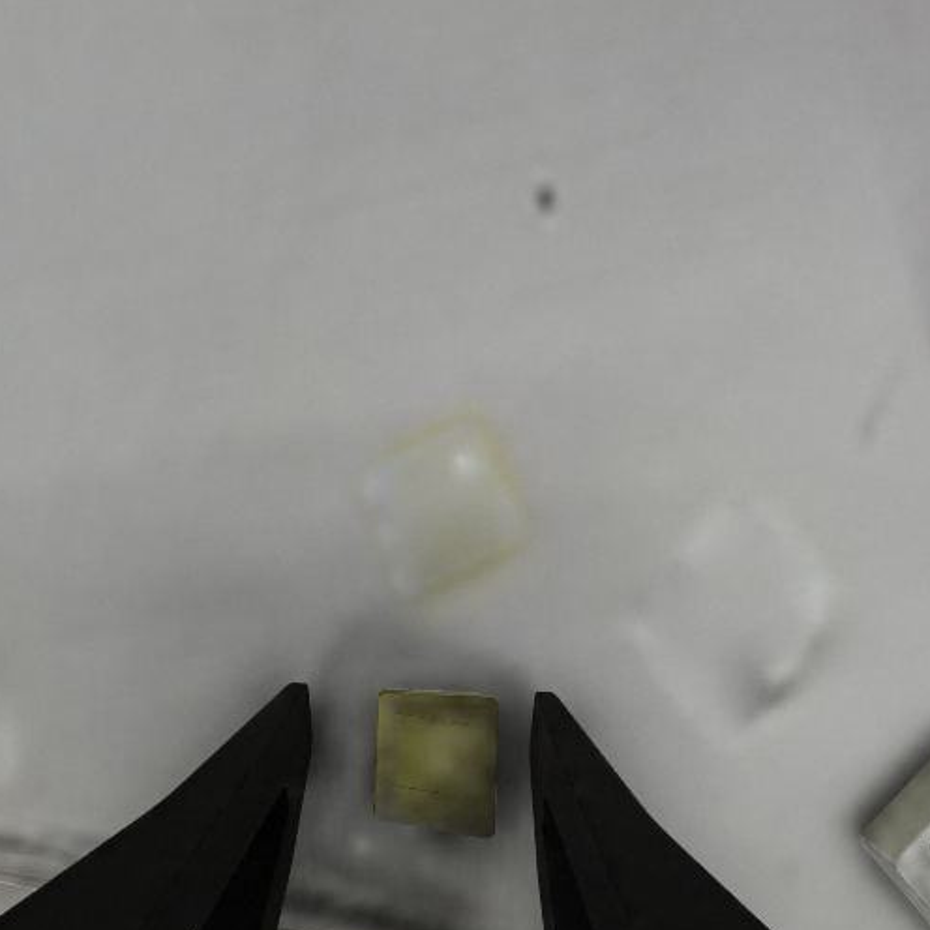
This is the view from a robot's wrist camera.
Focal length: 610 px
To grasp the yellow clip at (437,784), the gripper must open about 20 millimetres.
